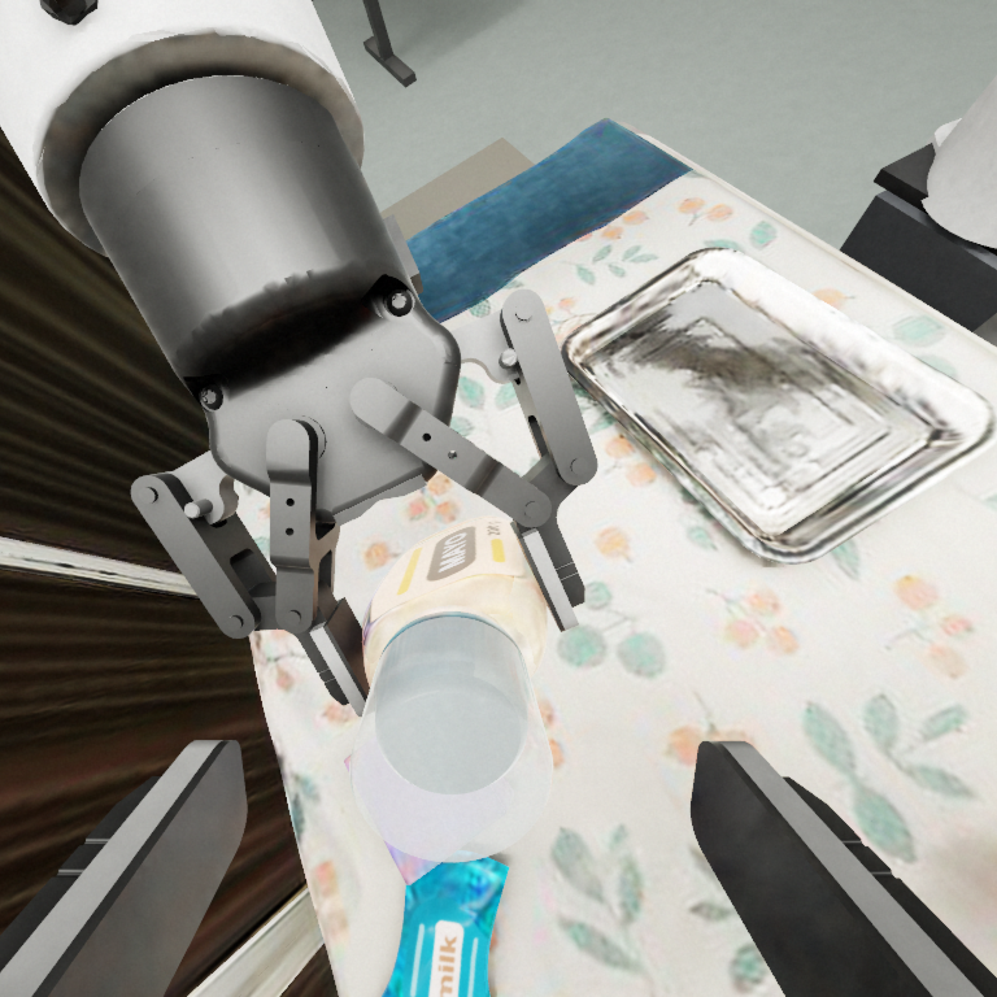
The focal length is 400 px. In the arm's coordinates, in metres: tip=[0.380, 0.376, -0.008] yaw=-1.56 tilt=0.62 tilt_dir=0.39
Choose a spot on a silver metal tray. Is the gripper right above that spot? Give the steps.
Silver metal tray: at (706, 361)
Spot straight below the gripper: (480, 741)
Offset right in the picture: about 0.160 m
Offset up in the picture: about 0.253 m
Picture right, in the arm's axes = (cos(yaw), sin(yaw)) = (cos(-1.56), sin(-1.56)) = (0.011, -1.000)
Picture up, in the arm's axes = (-sin(yaw), cos(yaw)) = (1.000, 0.011)
Move = offset right * picture right + offset up * picture up = 0.160 * (0.011, -1.000) + 0.253 * (1.000, 0.011) = (0.255, -0.157) m
New position = tip + move = (0.380, 0.376) + (0.255, -0.157) = (0.635, 0.219) m
Distance to move = sqrt(0.255^2 + (-0.157)^2) = 0.299 m
Lined up (within 0.02 m)? 0.299 >= 0.02, so no
